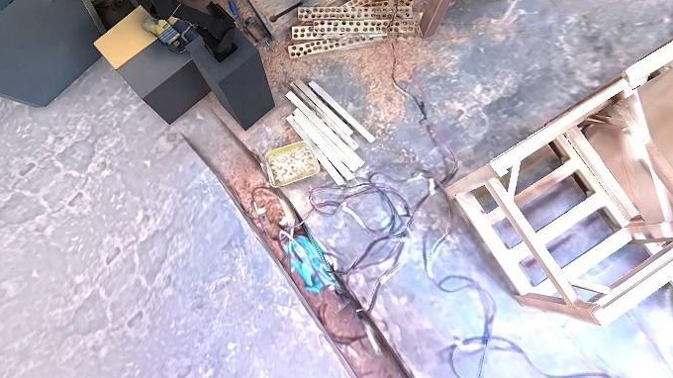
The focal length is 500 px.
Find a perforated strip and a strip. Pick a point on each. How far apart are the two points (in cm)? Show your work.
Perforated strip: pixel (356, 9), depth: about 178.9 cm
Strip: pixel (315, 139), depth: about 171.7 cm
Gap across the image: about 48.7 cm
Depth gap = 178.9 - 171.7 = 7.2 cm
Total distance = sqrt(gap across the image^2 + depth gap^2) = sqrt(48.7^2 + 7.2^2) = 49.2 cm
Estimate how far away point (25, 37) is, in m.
1.488
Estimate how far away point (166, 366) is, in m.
1.572
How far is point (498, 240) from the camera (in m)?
1.598
